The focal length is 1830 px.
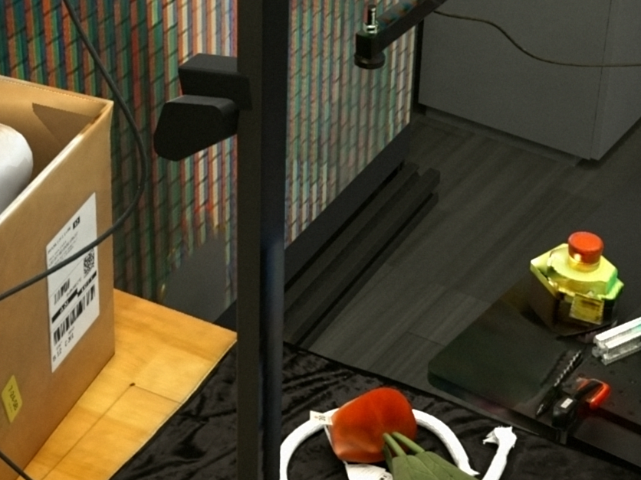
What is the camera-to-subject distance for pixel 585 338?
210.3 centimetres

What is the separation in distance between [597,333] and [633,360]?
0.060 metres

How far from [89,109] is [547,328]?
24.87 inches

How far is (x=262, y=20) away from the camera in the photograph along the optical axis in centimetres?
106.4

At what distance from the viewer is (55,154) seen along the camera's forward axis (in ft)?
6.106

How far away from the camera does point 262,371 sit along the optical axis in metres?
1.213

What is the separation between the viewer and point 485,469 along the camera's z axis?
1.842 m

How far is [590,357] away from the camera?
2.065 m

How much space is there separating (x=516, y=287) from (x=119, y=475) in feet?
1.980

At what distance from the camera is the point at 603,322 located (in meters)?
2.094

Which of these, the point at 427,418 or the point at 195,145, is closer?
the point at 195,145

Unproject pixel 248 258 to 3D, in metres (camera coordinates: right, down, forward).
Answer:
(-0.046, 0.012, 1.168)

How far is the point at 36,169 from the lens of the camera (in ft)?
6.170

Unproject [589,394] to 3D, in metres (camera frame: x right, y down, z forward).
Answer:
(0.292, 0.168, 1.978)

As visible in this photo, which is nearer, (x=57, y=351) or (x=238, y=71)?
(x=238, y=71)

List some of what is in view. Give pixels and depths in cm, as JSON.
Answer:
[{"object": "emergency stop button", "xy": [593, 288], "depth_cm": 207.8}]

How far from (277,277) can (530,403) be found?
887 mm

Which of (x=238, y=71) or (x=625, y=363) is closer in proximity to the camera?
(x=238, y=71)
